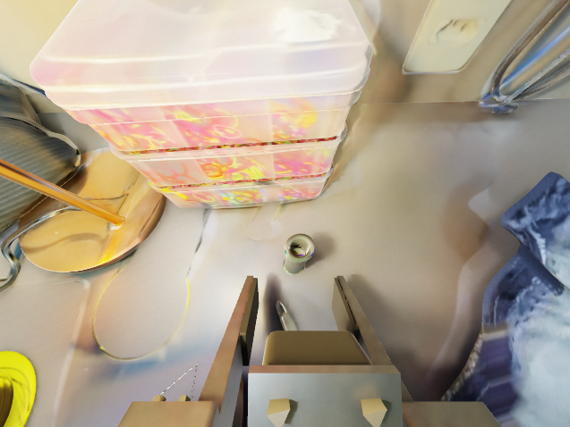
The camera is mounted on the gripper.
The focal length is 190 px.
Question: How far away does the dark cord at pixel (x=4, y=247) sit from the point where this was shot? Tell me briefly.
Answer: I'd estimate 16.0 cm.

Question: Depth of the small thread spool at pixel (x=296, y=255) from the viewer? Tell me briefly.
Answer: Looks like 14.6 cm.

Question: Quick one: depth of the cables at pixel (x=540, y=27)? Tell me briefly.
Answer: The depth is 18.2 cm.

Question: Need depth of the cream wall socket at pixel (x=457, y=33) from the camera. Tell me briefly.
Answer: Its depth is about 18.9 cm.

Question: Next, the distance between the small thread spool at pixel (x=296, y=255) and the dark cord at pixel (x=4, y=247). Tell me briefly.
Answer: About 24.6 cm, straight-line.

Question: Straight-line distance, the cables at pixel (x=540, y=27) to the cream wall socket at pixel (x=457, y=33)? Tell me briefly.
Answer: I get 7.3 cm.

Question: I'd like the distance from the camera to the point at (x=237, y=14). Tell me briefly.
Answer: That's 10.4 cm.

